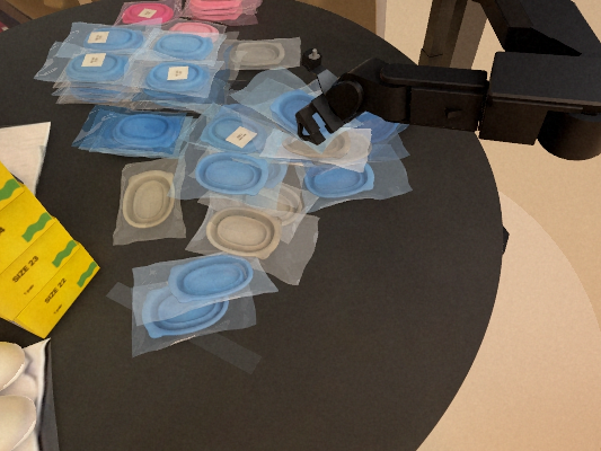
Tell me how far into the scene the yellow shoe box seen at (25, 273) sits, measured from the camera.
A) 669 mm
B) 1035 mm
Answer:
A
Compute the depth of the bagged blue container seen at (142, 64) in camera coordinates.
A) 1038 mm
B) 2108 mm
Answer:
A
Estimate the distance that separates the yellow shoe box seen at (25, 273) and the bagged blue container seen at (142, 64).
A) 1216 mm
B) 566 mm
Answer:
B
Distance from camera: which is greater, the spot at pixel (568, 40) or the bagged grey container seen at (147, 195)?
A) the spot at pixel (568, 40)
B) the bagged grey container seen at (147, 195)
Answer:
B
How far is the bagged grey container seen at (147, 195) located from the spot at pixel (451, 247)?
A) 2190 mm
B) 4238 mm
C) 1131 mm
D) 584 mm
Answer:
D
